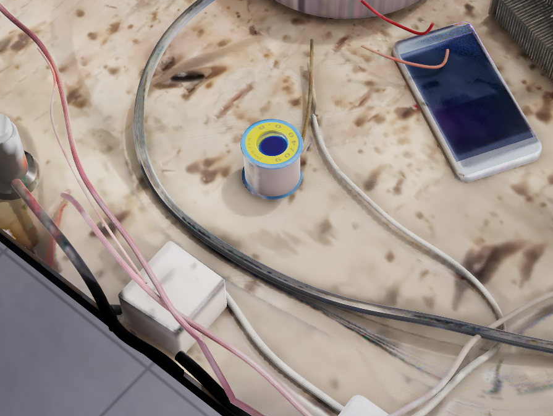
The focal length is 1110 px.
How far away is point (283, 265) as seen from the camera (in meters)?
0.846

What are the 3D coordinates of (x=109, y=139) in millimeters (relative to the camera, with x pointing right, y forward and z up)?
(-138, 914, 56)

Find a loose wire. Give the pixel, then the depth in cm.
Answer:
(311, 86), 92.6 cm

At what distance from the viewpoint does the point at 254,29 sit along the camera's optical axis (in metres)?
0.984

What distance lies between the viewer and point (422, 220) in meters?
0.870

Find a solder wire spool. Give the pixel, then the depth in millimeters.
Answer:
(271, 147), 860 millimeters

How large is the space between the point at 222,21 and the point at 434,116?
0.698 feet

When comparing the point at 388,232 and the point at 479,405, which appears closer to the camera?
the point at 479,405

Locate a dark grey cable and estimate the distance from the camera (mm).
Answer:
(531, 342), 787 mm

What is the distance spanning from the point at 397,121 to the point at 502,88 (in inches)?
3.65

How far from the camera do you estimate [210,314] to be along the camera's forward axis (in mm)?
802

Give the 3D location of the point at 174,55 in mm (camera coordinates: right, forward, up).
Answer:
(-89, 967, 133)

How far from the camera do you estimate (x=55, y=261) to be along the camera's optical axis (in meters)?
0.847

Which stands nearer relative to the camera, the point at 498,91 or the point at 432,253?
the point at 432,253

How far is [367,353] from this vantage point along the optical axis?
803mm

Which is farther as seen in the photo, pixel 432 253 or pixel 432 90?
pixel 432 90

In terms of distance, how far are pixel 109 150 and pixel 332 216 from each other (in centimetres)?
19.3

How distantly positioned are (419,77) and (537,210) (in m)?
0.156

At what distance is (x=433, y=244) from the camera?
2.811 ft

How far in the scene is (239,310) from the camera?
0.817 metres
